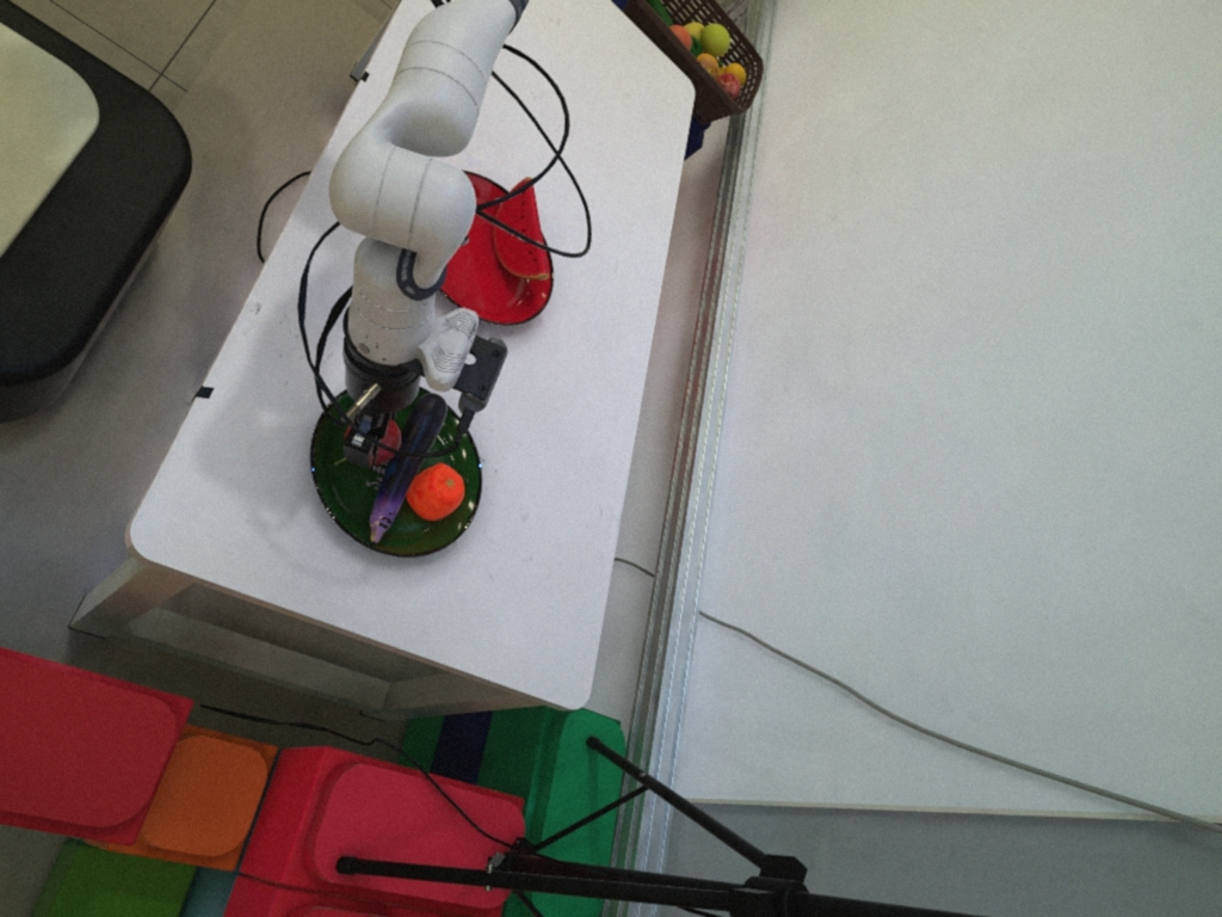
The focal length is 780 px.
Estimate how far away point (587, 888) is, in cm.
75.0
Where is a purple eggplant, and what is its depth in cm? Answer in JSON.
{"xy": [389, 497], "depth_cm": 91.4}
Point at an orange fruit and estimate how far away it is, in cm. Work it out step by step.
Position in the image: (427, 494)
Opposite edges: (415, 512), (455, 472)
Apparent size = √((455 - 415)² + (512 - 472)²) = 57 px
True size ≈ 6.9 cm
Depth = focal length · true size / apparent size = 780 · 6.9 / 57 = 94.4 cm
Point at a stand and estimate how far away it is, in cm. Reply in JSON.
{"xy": [609, 884], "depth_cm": 74.6}
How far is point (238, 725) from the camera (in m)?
1.269
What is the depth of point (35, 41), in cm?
113.0
